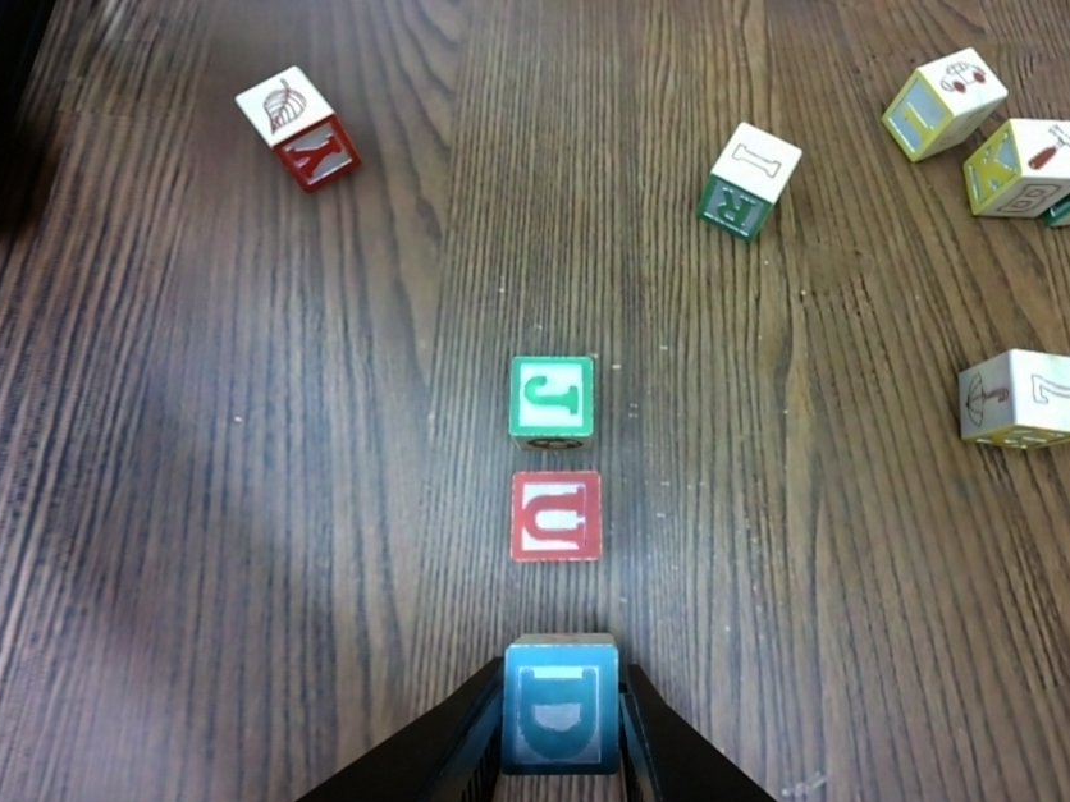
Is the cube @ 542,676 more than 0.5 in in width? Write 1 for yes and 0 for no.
1

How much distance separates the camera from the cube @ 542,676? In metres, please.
0.134 m.

